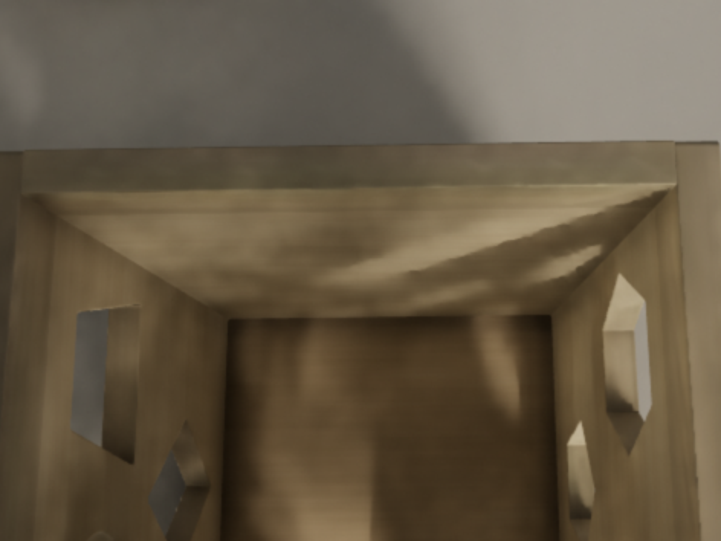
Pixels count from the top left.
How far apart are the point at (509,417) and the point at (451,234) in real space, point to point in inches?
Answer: ~4.5 inches
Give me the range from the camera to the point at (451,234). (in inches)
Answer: ~6.3 inches
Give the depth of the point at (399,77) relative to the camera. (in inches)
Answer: ~11.6 inches
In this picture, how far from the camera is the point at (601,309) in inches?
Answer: ~7.2 inches
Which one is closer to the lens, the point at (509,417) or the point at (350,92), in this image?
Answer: the point at (509,417)
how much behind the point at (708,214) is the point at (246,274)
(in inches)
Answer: ~2.9 inches
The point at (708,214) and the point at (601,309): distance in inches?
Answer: ~2.4 inches
